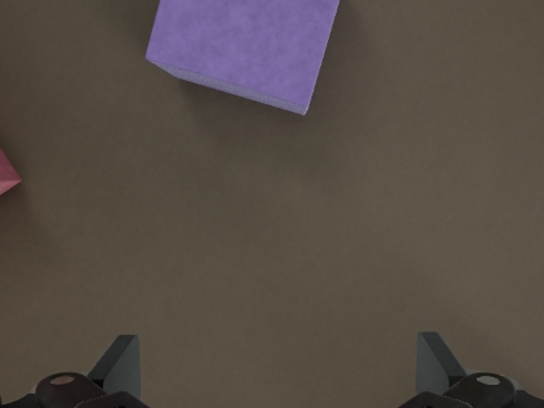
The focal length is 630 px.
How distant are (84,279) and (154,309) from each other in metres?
0.036

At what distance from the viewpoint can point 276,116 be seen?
0.958ft

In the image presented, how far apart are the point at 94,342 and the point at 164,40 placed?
15.2 cm

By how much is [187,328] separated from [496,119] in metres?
0.175

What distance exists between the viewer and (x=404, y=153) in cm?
29.2

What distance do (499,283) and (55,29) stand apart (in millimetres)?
236

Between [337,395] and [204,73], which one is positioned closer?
[204,73]

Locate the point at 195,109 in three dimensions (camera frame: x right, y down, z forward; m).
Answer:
(-0.035, -0.043, 0.293)

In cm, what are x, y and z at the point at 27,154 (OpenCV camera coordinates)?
(-11.3, -2.3, 29.7)

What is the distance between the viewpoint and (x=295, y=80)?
0.752 feet

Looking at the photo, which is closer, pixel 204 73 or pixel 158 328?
pixel 204 73

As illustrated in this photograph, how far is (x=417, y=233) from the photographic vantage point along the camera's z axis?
0.295m

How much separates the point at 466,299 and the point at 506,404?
0.164m

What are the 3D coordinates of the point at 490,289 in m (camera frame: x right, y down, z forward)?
(0.103, 0.041, 0.296)

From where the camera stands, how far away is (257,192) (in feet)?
0.969

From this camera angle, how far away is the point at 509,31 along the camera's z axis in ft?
0.939

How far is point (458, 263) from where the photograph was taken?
0.296 m

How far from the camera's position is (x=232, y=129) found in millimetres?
293

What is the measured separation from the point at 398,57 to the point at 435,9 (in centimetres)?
2.7

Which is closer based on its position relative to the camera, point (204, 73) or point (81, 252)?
point (204, 73)

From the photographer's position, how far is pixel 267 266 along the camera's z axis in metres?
0.298
